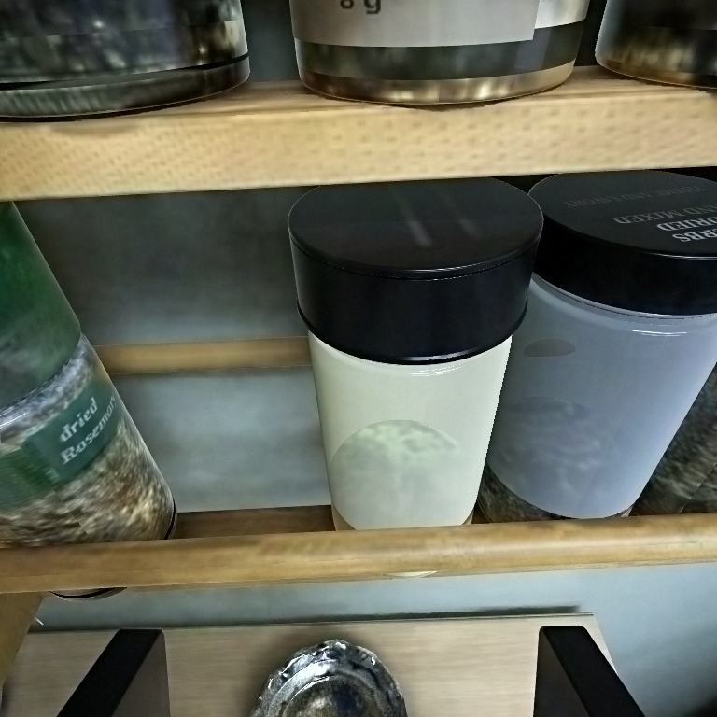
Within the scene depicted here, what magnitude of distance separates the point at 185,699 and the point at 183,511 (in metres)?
0.146

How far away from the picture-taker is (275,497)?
0.771ft

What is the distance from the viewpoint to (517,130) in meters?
0.066

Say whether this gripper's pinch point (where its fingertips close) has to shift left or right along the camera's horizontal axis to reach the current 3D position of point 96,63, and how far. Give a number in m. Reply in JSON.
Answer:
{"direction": "left", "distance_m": 0.033}

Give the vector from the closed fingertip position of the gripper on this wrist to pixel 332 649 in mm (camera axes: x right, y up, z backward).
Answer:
(-15, -129, -204)

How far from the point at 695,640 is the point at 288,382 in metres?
0.443

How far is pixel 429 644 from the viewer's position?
0.311 metres

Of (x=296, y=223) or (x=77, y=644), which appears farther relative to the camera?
(x=77, y=644)

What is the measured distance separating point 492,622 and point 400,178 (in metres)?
0.339

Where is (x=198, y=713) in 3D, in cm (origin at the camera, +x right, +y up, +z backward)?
(-9.9, -22.1, -28.5)

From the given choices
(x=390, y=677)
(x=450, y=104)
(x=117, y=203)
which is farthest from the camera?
(x=390, y=677)

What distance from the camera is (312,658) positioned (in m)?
0.287

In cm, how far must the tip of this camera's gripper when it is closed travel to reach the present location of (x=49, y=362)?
8.5

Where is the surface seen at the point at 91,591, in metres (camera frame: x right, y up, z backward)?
(-0.079, -0.069, -0.136)

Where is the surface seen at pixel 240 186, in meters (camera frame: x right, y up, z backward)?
(-0.018, 0.026, -0.070)

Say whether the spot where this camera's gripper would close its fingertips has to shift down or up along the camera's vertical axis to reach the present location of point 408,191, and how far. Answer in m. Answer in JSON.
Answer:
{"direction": "up", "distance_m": 0.089}

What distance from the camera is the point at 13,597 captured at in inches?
5.55

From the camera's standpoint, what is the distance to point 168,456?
0.695 feet

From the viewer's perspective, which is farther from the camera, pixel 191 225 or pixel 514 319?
pixel 191 225

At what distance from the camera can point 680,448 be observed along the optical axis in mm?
132

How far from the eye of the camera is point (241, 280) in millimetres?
154

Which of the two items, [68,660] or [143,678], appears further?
[68,660]

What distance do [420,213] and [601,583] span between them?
0.328 meters

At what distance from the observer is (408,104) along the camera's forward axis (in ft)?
0.210

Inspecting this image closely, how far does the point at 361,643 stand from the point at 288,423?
0.667ft

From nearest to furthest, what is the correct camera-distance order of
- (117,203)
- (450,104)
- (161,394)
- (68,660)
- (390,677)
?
(450,104) → (117,203) → (161,394) → (390,677) → (68,660)

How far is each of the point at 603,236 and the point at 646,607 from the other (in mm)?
372
